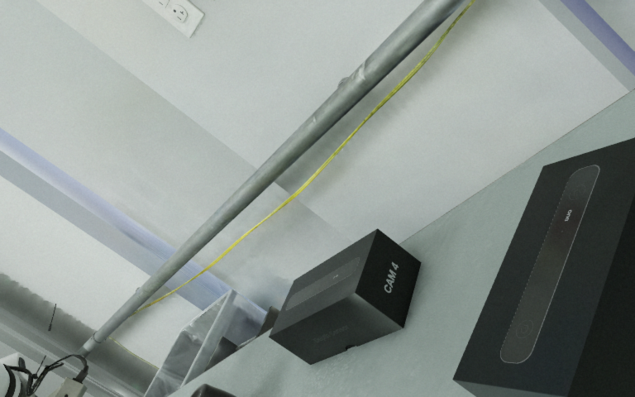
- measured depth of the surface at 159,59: 43 in
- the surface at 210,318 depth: 67 in
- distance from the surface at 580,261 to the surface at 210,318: 58 in
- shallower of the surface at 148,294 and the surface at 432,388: The surface at 432,388
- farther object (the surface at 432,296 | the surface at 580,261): The surface at 432,296
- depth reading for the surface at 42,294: 82 in
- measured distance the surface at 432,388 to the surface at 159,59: 33 in
